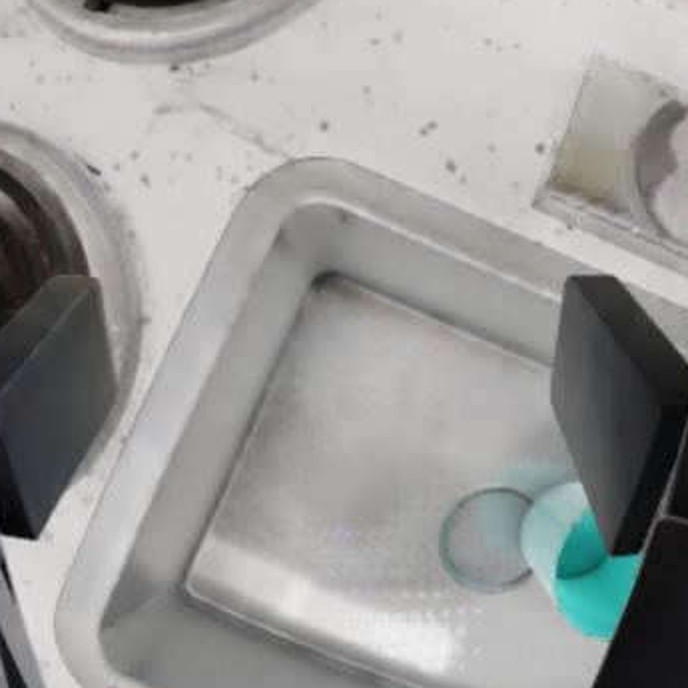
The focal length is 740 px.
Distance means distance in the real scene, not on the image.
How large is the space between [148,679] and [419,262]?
0.518ft

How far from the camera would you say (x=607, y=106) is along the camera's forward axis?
20.1 centimetres

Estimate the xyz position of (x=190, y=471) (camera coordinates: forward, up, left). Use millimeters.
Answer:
(234, -42, 49)

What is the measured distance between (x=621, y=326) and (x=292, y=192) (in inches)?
5.74

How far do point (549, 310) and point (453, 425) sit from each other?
0.238 ft

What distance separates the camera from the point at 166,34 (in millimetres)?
210

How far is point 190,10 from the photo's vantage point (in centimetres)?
21.6

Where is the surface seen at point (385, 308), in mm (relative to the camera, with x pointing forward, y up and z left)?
(282, 14, -16)

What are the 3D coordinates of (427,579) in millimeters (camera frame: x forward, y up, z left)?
(275, -91, -31)

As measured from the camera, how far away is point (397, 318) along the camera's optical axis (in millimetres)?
282

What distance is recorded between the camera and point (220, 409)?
0.24 m

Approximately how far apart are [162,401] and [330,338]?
0.09 meters

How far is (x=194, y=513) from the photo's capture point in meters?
0.26

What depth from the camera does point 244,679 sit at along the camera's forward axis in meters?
0.24

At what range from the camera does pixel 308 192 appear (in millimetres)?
217

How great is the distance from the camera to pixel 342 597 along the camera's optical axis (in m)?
0.28
